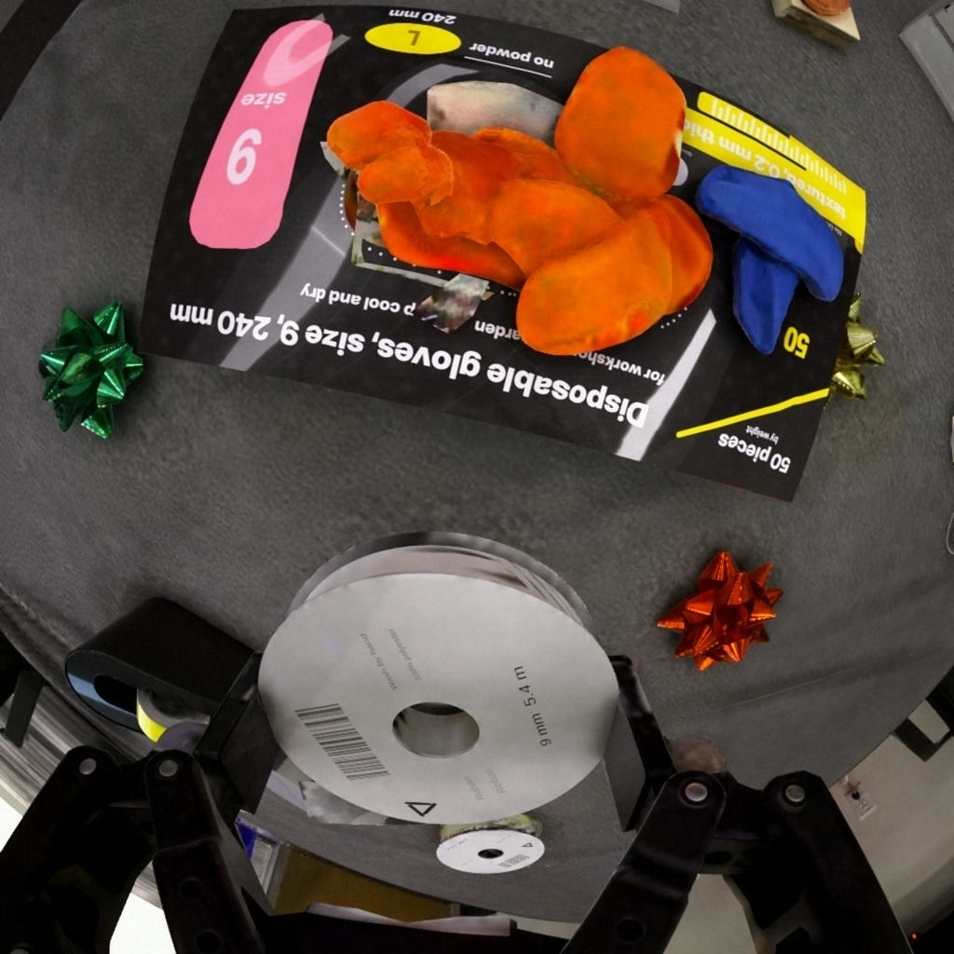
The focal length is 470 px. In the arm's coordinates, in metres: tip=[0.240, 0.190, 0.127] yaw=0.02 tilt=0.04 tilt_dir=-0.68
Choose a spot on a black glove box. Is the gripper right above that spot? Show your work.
Black glove box: at (563, 270)
Where the gripper would land: (449, 521)
Gap right in the picture ~ 0.032 m
Gap up in the picture ~ 0.099 m
Picture right, in the arm's axes = (cos(yaw), sin(yaw)) = (cos(0.02), sin(0.02)) = (1.000, 0.020)
Picture up, in the arm's axes = (-sin(yaw), cos(yaw)) = (-0.020, 1.000)
Move = gap right * picture right + gap up * picture up = 0.032 * (1.000, 0.020) + 0.099 * (-0.020, 1.000) = (0.030, 0.100) m
New position = tip + move = (0.240, 0.190) + (0.030, 0.100) = (0.270, 0.290) m
Distance to move = sqrt(0.030**2 + 0.100**2) = 0.104 m
Lined up (within 0.02 m)? 0.104 >= 0.02, so no
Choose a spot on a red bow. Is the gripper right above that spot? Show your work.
Red bow: at (715, 620)
Where the gripper would land: (449, 521)
Gap right in the picture ~ 0.136 m
Gap up in the picture ~ -0.055 m
Picture right, in the arm's axes = (cos(yaw), sin(yaw)) = (cos(0.02), sin(0.02)) = (1.000, 0.020)
Picture up, in the arm's axes = (-sin(yaw), cos(yaw)) = (-0.020, 1.000)
Move = gap right * picture right + gap up * picture up = 0.136 * (1.000, 0.020) + (-0.055) * (-0.020, 1.000) = (0.137, -0.052) m
New position = tip + move = (0.240, 0.190) + (0.137, -0.052) = (0.377, 0.138) m
Distance to move = sqrt(0.137**2 + (-0.052)**2) = 0.147 m
Lined up (within 0.02 m)? 0.147 >= 0.02, so no
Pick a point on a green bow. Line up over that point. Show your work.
Green bow: at (71, 382)
Where the gripper would land: (449, 521)
Gap right in the picture ~ -0.167 m
Gap up in the picture ~ 0.076 m
Picture right, in the arm's axes = (cos(yaw), sin(yaw)) = (cos(0.02), sin(0.02)) = (1.000, 0.020)
Picture up, in the arm's axes = (-sin(yaw), cos(yaw)) = (-0.020, 1.000)
Move = gap right * picture right + gap up * picture up = -0.167 * (1.000, 0.020) + 0.076 * (-0.020, 1.000) = (-0.169, 0.073) m
New position = tip + move = (0.240, 0.190) + (-0.169, 0.073) = (0.071, 0.263) m
Distance to move = sqrt((-0.169)**2 + 0.073**2) = 0.184 m
Already lined up (within 0.02 m)? 0.184 >= 0.02, so no
